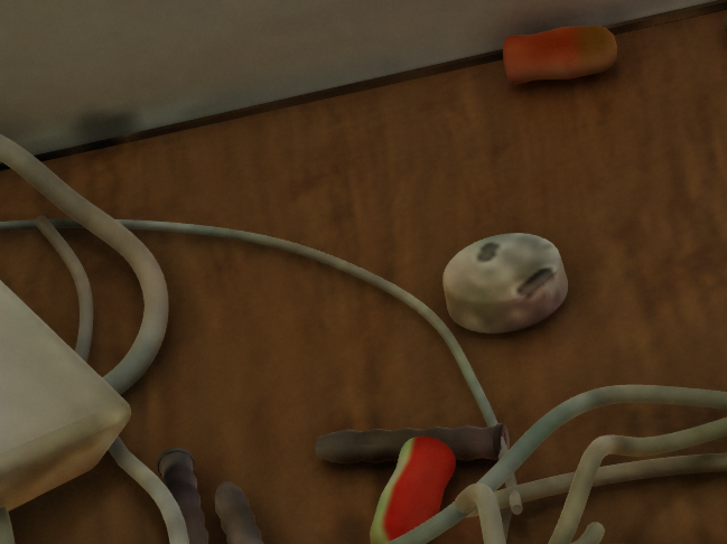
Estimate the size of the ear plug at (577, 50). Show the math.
True size ~ 2.6 cm
Edge pixels: (504, 62), (617, 45)
Size in pixels = sqrt((617 - 504)**2 + (62 - 45)**2) = 114 px
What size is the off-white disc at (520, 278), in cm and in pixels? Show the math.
True size ~ 2.6 cm
Edge pixels: (446, 297), (564, 268)
Size in pixels = sqrt((564 - 446)**2 + (297 - 268)**2) = 122 px
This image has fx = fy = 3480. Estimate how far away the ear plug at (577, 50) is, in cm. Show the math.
Distance from the camera = focal length * true size / size in pixels = 3480 * 2.6 / 114 = 79.4 cm
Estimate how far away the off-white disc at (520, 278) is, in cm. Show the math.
Distance from the camera = focal length * true size / size in pixels = 3480 * 2.6 / 122 = 74.2 cm
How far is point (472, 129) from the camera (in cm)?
79.2
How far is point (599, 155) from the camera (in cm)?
77.3
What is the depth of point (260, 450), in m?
0.711
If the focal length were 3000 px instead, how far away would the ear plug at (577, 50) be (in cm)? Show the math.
Distance from the camera = focal length * true size / size in pixels = 3000 * 2.6 / 114 = 68.4 cm
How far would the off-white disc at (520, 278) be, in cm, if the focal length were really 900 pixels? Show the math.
Distance from the camera = focal length * true size / size in pixels = 900 * 2.6 / 122 = 19.2 cm
